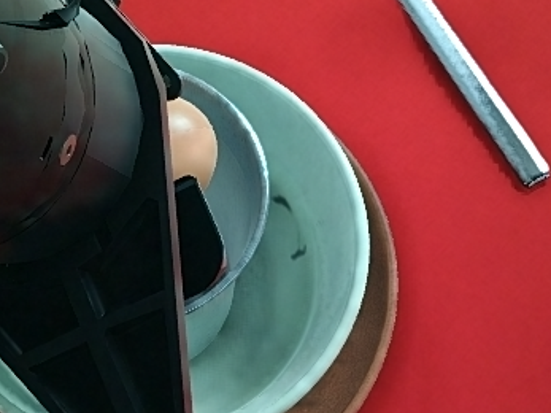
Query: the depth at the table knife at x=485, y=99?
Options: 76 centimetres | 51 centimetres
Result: 51 centimetres
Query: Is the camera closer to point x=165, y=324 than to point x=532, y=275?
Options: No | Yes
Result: Yes
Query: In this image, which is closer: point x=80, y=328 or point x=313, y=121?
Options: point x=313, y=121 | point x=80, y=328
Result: point x=80, y=328
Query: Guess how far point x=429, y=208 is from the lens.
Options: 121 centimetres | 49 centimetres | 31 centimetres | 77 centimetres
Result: 49 centimetres
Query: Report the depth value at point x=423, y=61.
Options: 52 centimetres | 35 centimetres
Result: 52 centimetres
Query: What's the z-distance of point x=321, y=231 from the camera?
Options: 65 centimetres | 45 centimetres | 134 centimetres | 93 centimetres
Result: 45 centimetres
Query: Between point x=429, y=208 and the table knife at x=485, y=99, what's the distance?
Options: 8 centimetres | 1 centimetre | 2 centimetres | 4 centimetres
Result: 4 centimetres
